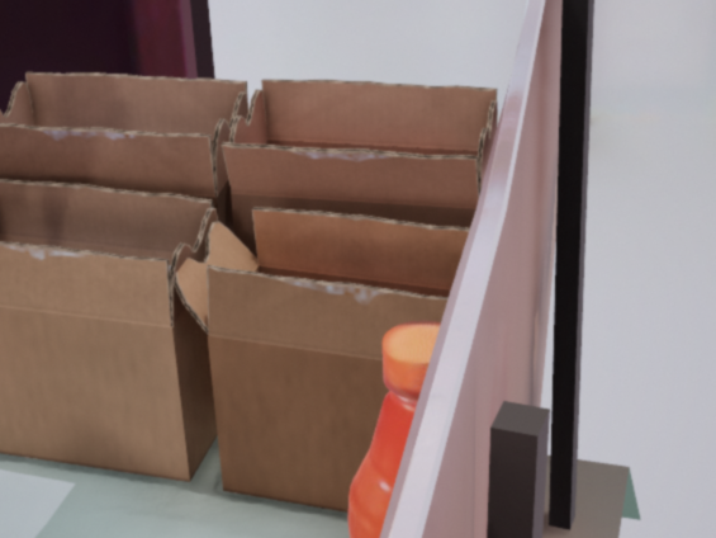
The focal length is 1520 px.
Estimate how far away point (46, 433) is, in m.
1.207
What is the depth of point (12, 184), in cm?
121.8
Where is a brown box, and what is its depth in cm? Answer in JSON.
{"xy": [19, 293], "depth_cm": 114.2}
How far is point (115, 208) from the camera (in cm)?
120.2
